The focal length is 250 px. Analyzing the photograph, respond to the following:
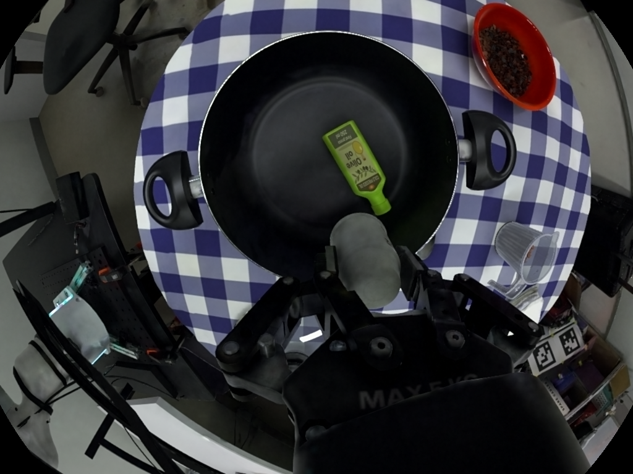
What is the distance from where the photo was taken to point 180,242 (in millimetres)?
353

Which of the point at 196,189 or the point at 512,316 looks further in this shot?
the point at 196,189

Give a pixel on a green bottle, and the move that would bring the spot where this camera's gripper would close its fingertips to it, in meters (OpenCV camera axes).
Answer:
[339,142], offset (-0.007, -0.121, 0.098)

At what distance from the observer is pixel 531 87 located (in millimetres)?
225

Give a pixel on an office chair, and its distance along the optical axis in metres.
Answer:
[129,41], 0.642 metres

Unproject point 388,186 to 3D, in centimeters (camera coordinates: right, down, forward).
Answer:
(9.5, -6.6, 31.1)

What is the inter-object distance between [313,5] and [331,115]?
168 mm

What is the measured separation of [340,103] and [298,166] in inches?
3.81

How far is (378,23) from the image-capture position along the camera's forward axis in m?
0.233

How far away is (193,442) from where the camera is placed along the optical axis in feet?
2.164

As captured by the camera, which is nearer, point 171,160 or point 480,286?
point 480,286

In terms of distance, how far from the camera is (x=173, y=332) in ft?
1.594

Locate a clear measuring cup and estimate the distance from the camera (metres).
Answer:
(510, 237), 0.294 metres

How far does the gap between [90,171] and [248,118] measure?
1519mm

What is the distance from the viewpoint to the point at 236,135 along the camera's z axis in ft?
0.900

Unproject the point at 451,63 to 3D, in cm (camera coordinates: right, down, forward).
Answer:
(18.7, -24.0, 24.6)

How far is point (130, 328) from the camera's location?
41.1cm

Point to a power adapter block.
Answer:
[67, 181]

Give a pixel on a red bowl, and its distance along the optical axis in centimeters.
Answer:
(531, 97), 22.4 centimeters

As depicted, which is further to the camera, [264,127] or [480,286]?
[264,127]

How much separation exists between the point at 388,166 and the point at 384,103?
3.25 inches

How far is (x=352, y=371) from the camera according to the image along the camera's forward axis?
0.069 metres
